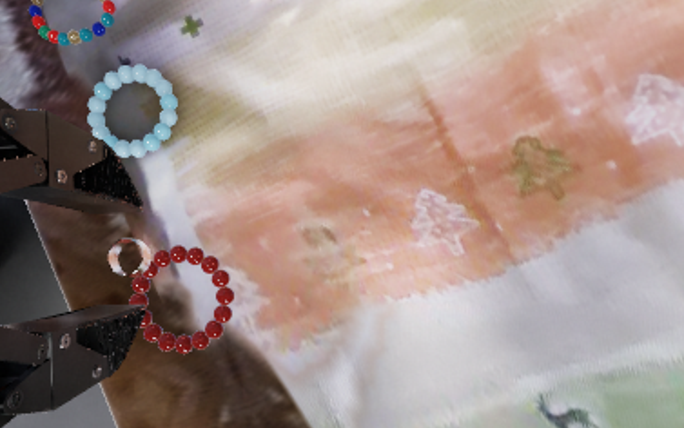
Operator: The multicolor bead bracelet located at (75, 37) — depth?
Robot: 24.6 cm
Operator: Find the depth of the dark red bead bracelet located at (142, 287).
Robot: 22.8 cm
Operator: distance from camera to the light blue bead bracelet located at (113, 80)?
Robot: 24.7 cm
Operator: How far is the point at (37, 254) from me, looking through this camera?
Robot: 50.1 cm
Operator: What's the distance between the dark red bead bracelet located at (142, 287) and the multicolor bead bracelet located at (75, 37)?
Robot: 19.5 cm
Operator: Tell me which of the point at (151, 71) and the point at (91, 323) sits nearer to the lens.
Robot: the point at (91, 323)
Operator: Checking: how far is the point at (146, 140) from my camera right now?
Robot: 24.3 cm
